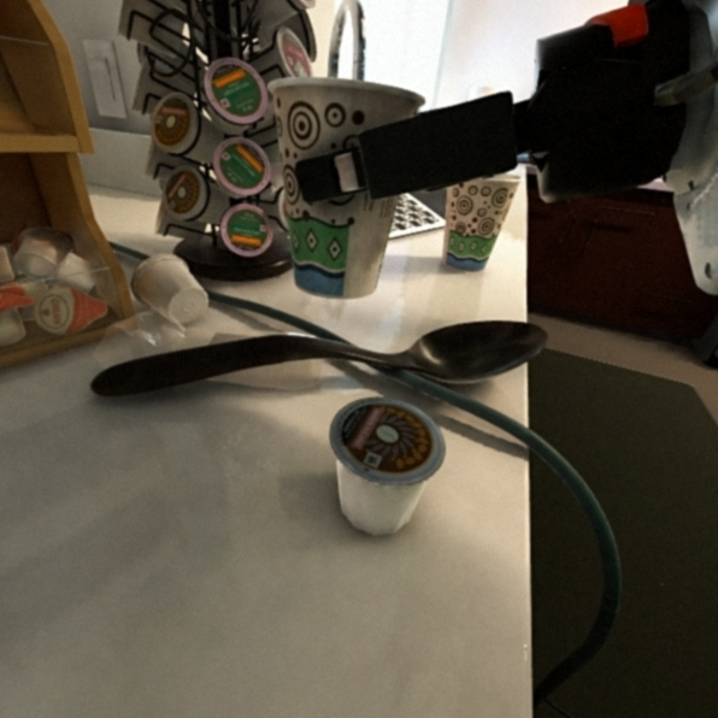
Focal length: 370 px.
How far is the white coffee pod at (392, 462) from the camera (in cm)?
15.6
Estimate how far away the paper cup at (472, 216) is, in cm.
45.0
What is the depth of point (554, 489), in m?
1.221
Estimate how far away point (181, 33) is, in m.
0.321
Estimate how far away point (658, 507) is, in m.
1.192
